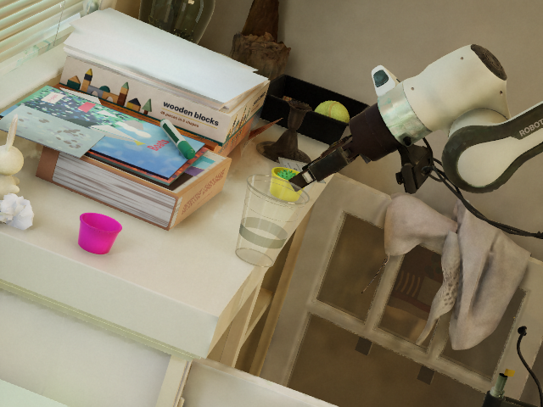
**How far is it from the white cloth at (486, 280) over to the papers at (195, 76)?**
I'd say 0.72 metres.

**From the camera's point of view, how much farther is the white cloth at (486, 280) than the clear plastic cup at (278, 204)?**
That's about 0.78 metres.

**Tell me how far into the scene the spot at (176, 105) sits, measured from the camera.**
Roughly 2.58 metres.

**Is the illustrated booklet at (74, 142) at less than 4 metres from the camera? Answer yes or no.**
yes

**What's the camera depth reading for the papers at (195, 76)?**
About 2.64 metres.

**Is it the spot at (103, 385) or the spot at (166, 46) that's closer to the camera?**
The spot at (103, 385) sits closer.

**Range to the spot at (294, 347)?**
Around 3.26 metres.

